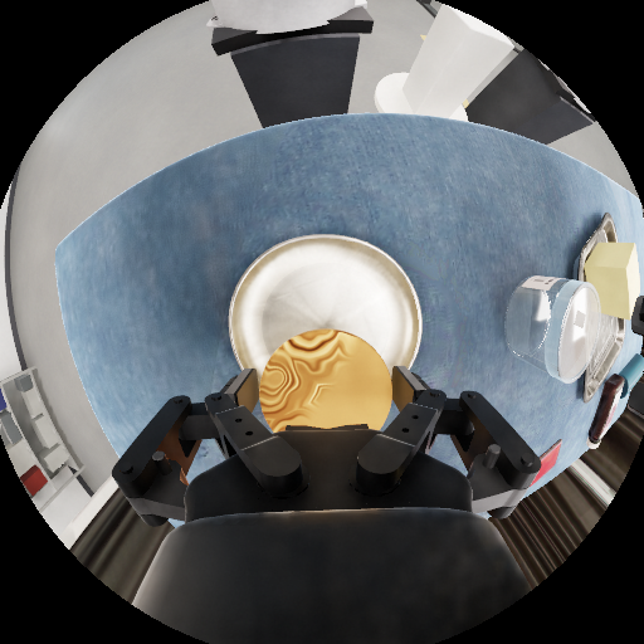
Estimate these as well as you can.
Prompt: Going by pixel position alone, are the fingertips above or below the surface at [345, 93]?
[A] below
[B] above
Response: A

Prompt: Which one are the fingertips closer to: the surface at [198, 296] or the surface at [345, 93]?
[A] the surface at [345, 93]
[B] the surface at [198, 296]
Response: B

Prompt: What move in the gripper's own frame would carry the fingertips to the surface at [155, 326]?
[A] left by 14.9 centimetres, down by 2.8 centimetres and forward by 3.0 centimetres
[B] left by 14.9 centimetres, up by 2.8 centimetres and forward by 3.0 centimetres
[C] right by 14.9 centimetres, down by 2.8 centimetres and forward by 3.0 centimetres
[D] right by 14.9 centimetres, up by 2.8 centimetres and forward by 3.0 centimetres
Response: B

